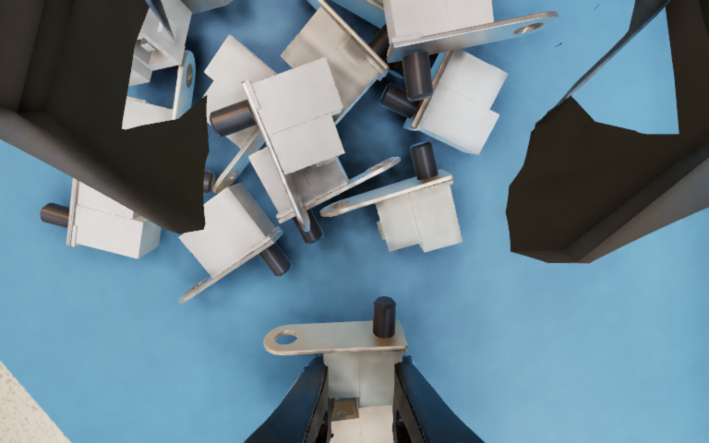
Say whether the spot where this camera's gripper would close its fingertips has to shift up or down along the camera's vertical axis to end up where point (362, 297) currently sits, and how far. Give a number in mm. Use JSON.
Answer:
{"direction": "up", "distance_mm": 18}

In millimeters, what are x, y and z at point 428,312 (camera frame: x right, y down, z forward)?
(25, 31, 117)

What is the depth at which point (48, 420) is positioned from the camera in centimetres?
110.2

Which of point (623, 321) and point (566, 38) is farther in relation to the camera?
point (623, 321)

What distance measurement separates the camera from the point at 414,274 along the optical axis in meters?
0.114

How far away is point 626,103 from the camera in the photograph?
10.1 centimetres

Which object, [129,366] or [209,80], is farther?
[129,366]

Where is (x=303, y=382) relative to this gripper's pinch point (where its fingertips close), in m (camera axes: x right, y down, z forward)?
(-0.014, -0.006, -0.019)

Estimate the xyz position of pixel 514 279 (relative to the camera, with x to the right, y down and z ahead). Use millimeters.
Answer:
(53, 19, 114)

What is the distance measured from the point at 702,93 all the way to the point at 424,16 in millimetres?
67

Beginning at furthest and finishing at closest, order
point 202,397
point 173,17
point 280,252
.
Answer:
point 202,397 > point 280,252 > point 173,17

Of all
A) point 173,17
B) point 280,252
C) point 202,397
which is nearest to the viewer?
point 173,17

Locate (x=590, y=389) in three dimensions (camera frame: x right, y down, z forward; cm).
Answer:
(8.5, 6.1, 12.5)

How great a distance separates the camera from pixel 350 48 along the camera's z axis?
0.282ft

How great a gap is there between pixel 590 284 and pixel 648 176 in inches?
4.69

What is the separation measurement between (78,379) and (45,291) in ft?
0.115

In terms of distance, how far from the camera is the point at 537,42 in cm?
9.7

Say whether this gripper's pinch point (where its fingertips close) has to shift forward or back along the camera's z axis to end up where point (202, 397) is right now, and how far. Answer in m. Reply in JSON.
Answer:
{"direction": "forward", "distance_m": 0.026}

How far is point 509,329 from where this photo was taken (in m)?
0.119

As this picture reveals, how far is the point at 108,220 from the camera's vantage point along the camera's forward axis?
9.7 cm

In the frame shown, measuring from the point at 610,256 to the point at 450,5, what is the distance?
0.306 feet

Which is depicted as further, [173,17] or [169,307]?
[169,307]

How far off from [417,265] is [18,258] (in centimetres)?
13.1

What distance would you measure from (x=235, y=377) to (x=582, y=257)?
0.434 feet

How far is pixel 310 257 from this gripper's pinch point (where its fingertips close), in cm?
3.8

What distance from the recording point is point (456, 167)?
0.345 feet

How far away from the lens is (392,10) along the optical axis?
0.073 metres
